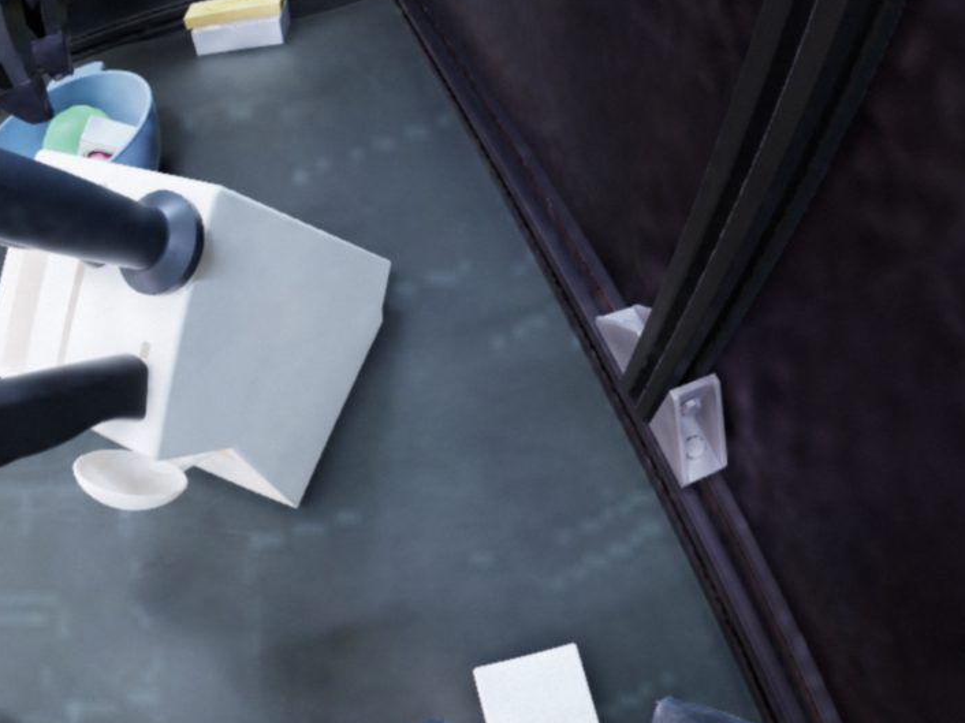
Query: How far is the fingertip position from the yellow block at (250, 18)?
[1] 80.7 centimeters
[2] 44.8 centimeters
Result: 2
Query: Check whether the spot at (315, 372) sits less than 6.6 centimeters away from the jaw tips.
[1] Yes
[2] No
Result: 2
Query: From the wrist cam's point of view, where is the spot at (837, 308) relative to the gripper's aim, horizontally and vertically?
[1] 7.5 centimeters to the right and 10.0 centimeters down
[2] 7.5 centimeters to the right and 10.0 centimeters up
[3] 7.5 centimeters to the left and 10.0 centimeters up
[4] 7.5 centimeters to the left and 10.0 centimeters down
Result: 2
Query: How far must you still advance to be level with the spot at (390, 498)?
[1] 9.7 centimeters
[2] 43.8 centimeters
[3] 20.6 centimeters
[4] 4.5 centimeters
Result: 1
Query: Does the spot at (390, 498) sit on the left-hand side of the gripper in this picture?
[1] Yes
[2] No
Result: 1
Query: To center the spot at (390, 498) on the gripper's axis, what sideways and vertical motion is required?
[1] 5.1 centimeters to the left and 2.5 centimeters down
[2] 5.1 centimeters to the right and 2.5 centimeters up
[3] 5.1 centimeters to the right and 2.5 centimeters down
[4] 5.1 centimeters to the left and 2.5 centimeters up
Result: 4
